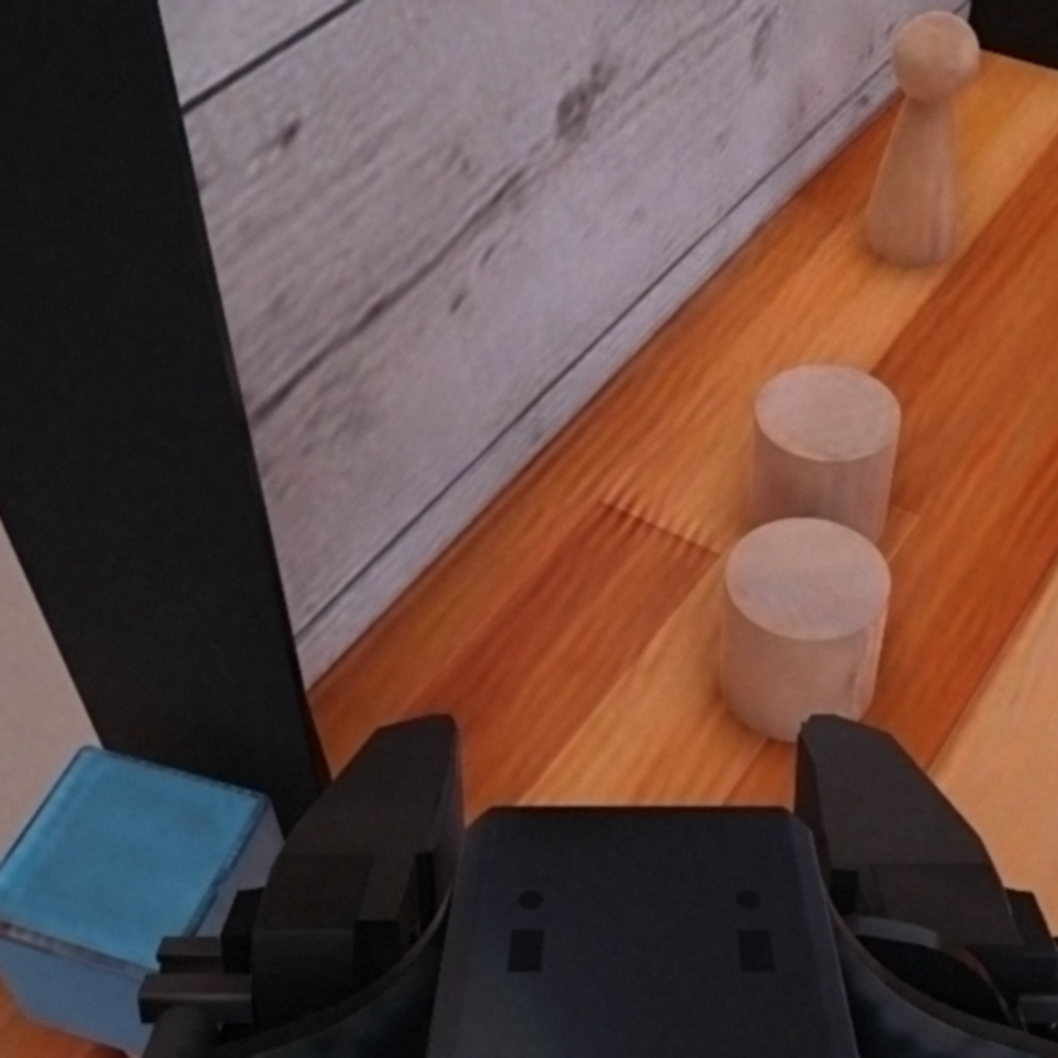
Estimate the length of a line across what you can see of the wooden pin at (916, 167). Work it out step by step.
Actual span ~ 6.2 cm
Endpoints: (905, 266), (936, 11)
Span in pixels = sqrt((936 - 905)**2 + (266 - 11)**2) = 257 px
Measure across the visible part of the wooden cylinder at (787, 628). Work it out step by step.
Actual span ~ 2.9 cm
Endpoints: (722, 625), (883, 634)
Span in pixels = sqrt((883 - 722)**2 + (634 - 625)**2) = 161 px
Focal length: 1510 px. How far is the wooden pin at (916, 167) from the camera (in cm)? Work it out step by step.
Distance = focal length * actual span / span in pixels = 1510 * 6.2 / 257 = 36.4 cm
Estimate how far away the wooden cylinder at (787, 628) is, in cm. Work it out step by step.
Distance = focal length * actual span / span in pixels = 1510 * 2.9 / 161 = 27.2 cm
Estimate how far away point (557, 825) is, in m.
0.123
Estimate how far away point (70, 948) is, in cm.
19.2
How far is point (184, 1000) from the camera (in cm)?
15.1
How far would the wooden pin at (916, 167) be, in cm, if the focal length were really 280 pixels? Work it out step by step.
Distance = focal length * actual span / span in pixels = 280 * 6.2 / 257 = 6.8 cm
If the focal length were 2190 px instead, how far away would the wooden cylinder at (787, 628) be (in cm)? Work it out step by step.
Distance = focal length * actual span / span in pixels = 2190 * 2.9 / 161 = 39.4 cm
